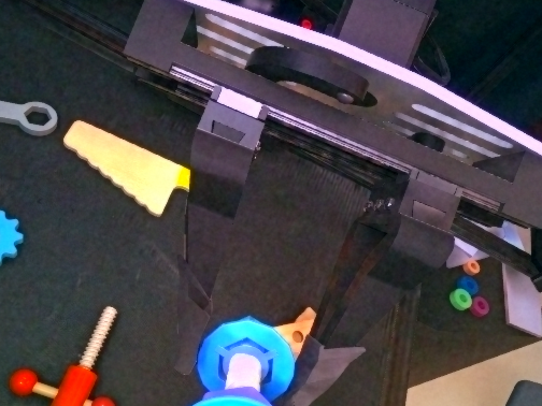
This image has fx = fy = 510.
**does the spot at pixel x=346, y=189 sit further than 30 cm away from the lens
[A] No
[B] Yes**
B

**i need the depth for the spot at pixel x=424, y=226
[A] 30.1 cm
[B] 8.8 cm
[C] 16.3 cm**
C

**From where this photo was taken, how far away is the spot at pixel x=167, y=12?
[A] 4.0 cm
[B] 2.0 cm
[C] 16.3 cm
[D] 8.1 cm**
C

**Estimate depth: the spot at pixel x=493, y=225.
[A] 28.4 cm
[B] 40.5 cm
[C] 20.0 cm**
C

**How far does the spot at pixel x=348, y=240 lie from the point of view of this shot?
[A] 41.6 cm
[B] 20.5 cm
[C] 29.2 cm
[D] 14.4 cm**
B

